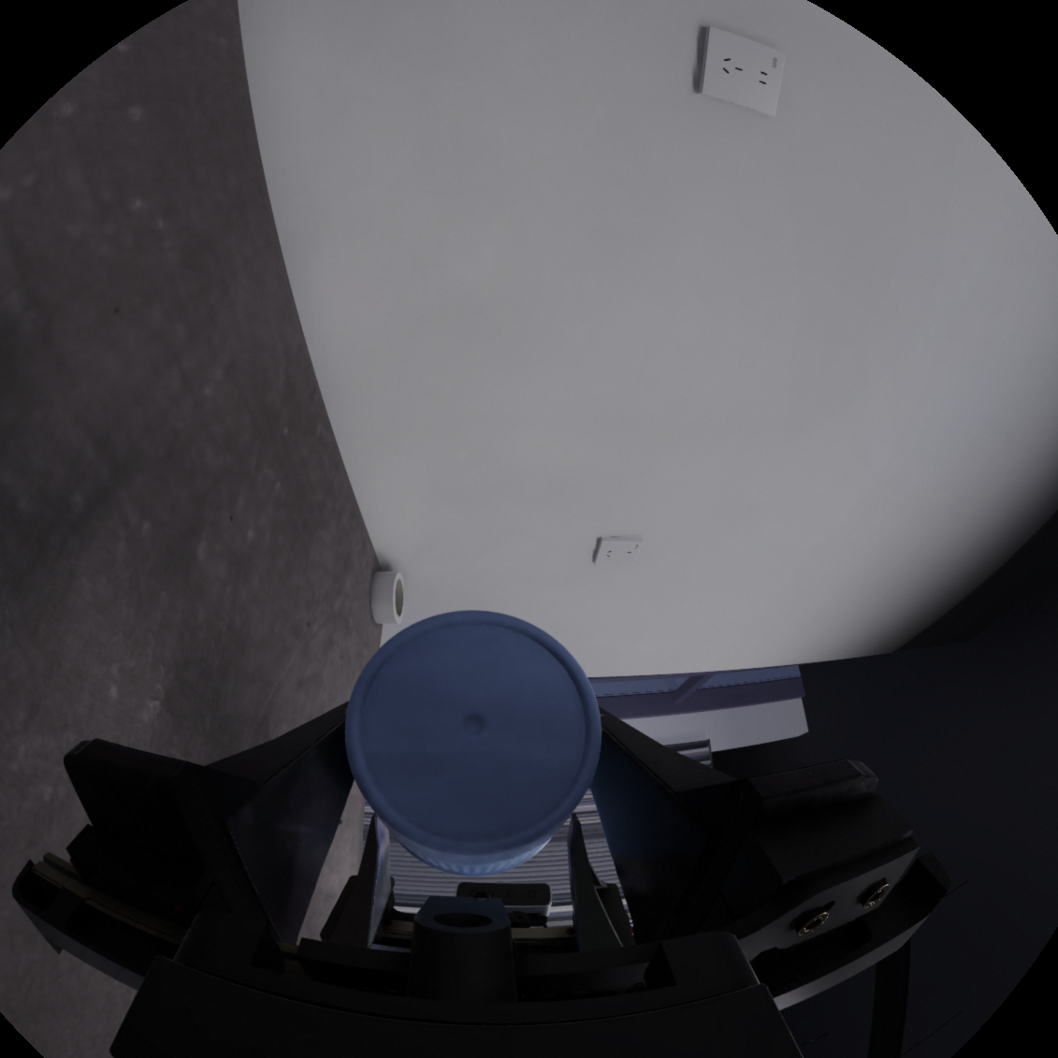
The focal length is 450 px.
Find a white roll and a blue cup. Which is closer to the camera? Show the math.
White roll: at (386, 581), depth ~ 88.3 cm
Blue cup: at (492, 707), depth ~ 9.4 cm
Comparison: 9.4 < 88.3
Closer to the camera: blue cup
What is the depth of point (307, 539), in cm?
56.0
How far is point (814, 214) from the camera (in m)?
0.316
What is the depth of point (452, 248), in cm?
41.2
